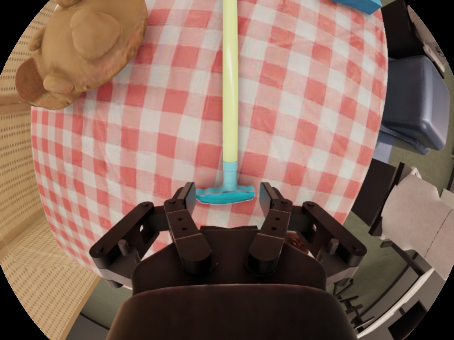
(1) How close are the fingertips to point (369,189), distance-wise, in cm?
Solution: 35.6 centimetres, roughly.
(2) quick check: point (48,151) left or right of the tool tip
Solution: For point (48,151), it's left.
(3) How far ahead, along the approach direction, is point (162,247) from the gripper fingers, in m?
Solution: I'd say 0.072 metres.
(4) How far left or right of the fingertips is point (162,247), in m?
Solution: Looks like 0.116 metres left.
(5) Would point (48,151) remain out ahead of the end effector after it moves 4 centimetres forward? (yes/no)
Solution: Yes.
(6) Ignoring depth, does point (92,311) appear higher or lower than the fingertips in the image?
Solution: In the image, point (92,311) appears lower than the fingertips.
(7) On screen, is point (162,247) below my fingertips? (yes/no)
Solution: Yes.
